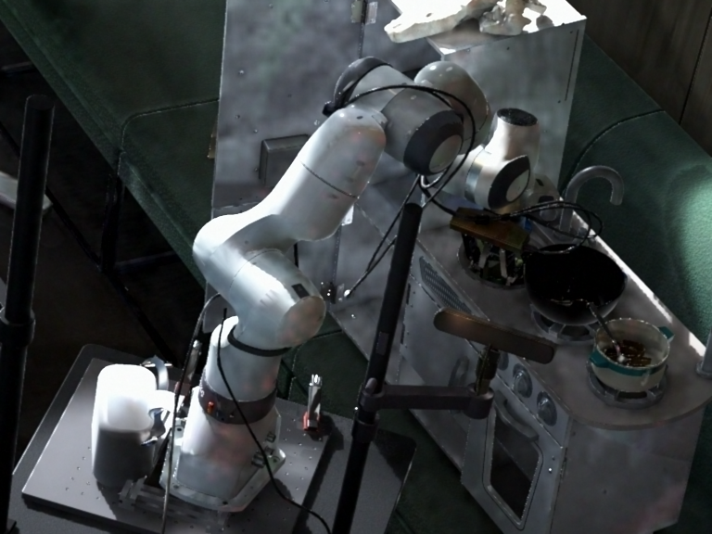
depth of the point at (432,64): 3.96 meters
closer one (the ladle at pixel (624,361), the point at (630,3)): the ladle at pixel (624,361)
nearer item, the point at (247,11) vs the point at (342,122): the point at (342,122)
